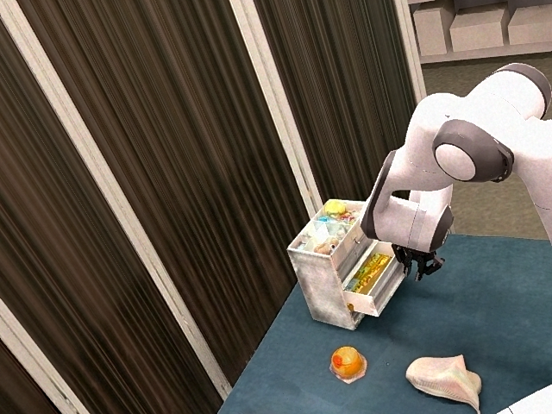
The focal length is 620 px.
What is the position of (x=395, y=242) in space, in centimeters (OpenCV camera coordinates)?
(25.0, 7.5, 129.8)

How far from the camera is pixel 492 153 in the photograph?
87.6 cm

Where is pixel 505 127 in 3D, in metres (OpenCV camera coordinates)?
(0.329, -0.114, 0.887)

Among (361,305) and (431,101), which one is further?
(361,305)

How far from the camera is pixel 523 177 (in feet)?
3.002

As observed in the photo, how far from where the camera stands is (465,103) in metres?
0.925

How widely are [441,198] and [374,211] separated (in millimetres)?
143

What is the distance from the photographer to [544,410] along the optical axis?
0.445 meters

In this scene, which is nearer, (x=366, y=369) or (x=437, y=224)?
(x=437, y=224)

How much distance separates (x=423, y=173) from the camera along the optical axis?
3.518 ft

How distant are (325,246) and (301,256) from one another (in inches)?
2.54

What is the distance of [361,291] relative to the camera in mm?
1515

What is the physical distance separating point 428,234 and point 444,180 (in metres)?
0.203

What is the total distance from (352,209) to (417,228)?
338 millimetres

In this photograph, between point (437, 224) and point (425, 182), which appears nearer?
point (425, 182)

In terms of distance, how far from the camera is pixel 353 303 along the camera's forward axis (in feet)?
4.921

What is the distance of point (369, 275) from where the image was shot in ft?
5.040

